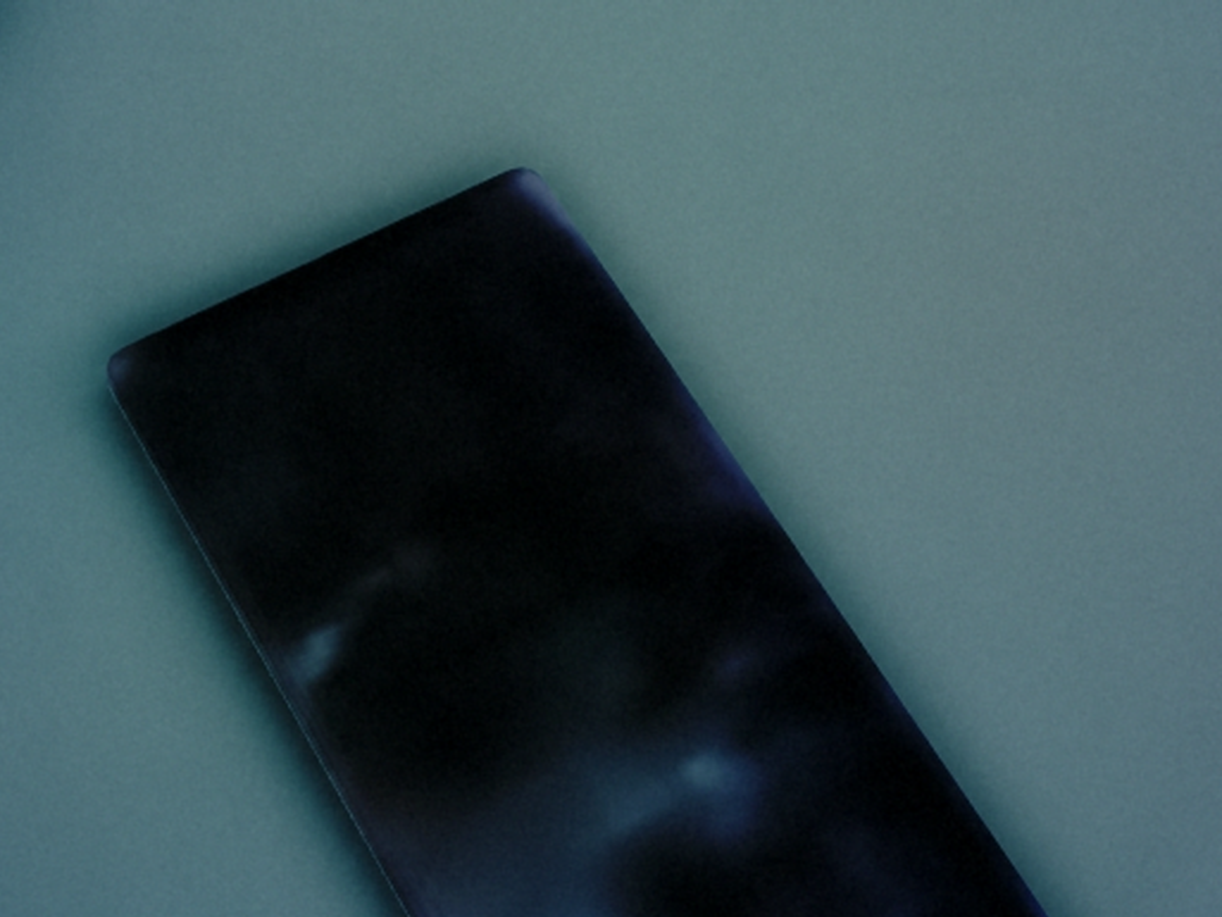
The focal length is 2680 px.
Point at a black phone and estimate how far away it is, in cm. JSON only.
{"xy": [506, 518], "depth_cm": 39.2}
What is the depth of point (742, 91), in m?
0.441
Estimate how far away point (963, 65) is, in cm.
44.4
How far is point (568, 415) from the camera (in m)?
0.400
